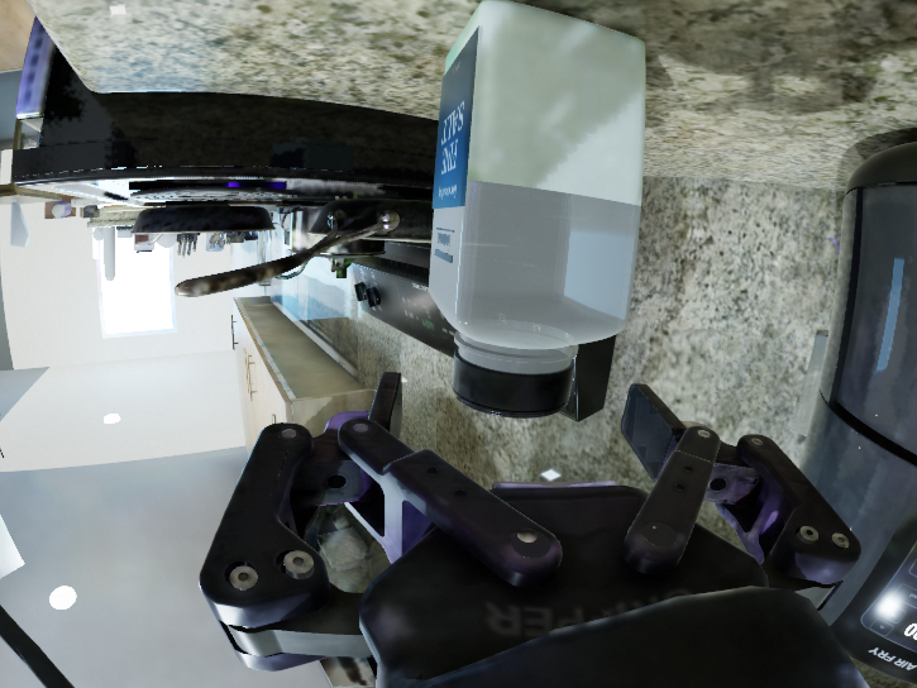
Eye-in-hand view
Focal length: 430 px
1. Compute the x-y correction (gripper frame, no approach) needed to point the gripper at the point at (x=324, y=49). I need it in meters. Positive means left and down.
0.090, -0.152
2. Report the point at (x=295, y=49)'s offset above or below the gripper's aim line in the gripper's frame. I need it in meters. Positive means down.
-0.154
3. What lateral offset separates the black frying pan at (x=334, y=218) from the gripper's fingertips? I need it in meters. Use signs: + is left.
0.147
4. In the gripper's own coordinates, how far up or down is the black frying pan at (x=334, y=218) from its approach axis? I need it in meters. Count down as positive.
-0.044
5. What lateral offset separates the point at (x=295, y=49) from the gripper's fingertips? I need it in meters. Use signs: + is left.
0.106
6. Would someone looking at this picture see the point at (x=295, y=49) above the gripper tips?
yes
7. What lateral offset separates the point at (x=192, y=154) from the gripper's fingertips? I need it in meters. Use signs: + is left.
0.205
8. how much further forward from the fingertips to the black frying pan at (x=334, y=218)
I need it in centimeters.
29.5
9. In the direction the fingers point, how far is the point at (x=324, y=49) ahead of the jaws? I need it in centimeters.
7.0
